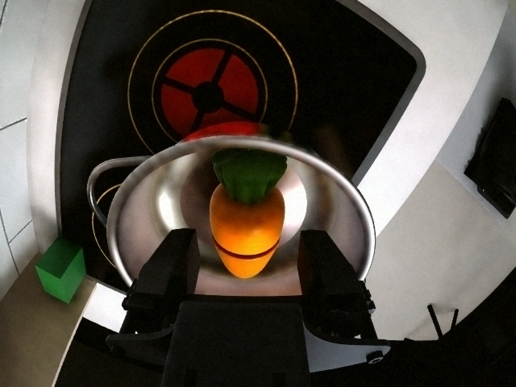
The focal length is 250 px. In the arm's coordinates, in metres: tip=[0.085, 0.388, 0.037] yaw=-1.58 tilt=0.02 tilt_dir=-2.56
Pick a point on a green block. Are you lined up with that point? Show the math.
Green block: at (69, 272)
Spot straight below the gripper: (249, 213)
Offset right in the image ≈ -0.146 m
Offset up in the image ≈ -0.046 m
Image right, in the arm's axes = (cos(yaw), sin(yaw)) = (cos(-1.58), sin(-1.58)) = (-0.009, -1.000)
Image up, in the arm's axes = (-sin(yaw), cos(yaw)) = (1.000, -0.009)
Move = offset right × image right + offset up × image up = -0.146 × (-0.009, -1.000) + (-0.046) × (1.000, -0.009) = (-0.045, 0.146) m
Goal = tip + move = (0.085, 0.388) + (-0.045, 0.146) = (0.040, 0.534) m
Length of the move = √((-0.045)² + 0.146²) = 0.153 m
Lined up (within 0.02 m)? 0.153 ≥ 0.02, so no
